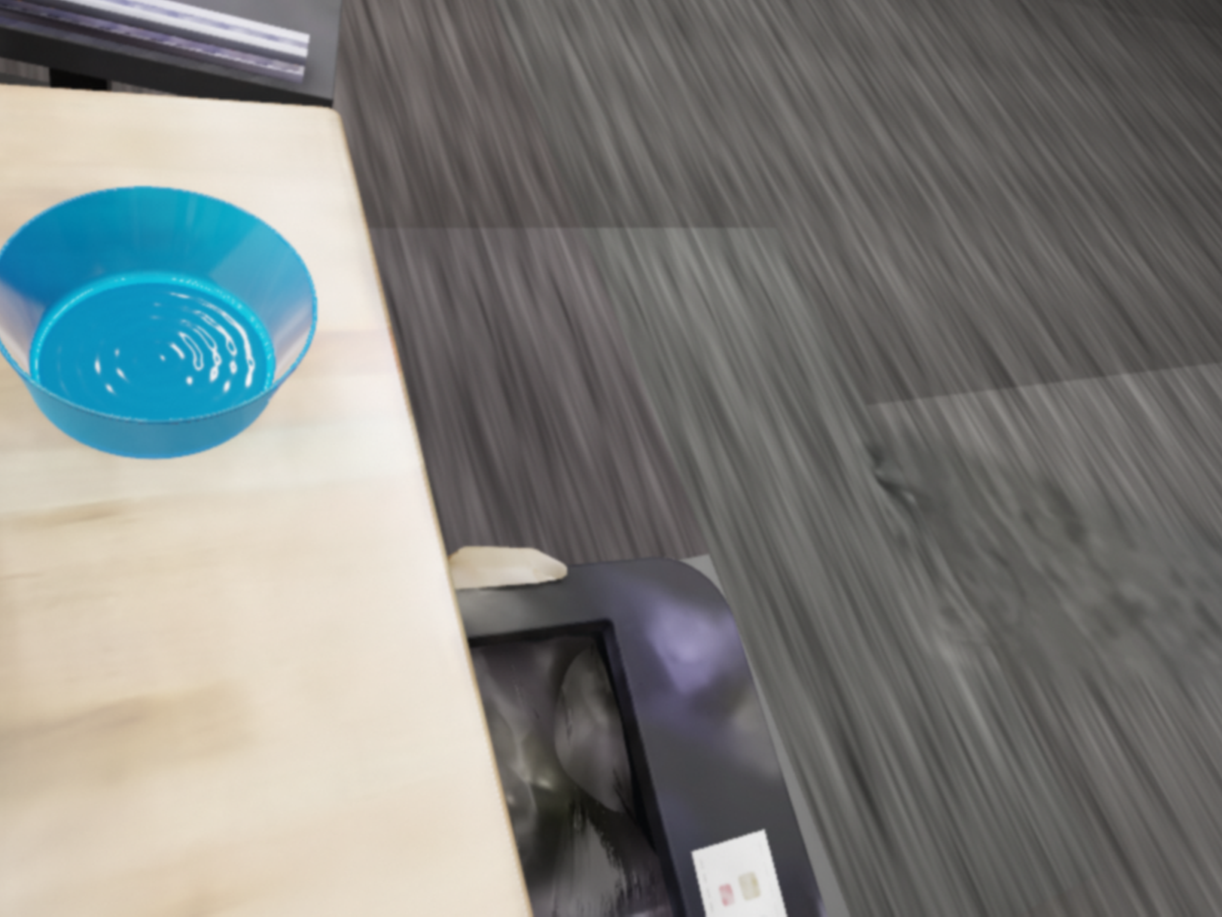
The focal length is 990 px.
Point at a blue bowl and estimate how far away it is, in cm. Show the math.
Location: (185, 350)
Edges: (31, 397), (275, 230)
Size in pixels = √((275 − 31)² + (397 − 230)²) = 296 px
Real size ≈ 12.0 cm
Distance from the camera = focal length × real size ÷ size in pixels = 990 × 12.0 ÷ 296 = 40.1 cm
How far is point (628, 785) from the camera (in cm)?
90.0
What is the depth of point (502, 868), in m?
0.37
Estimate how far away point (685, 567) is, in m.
0.99
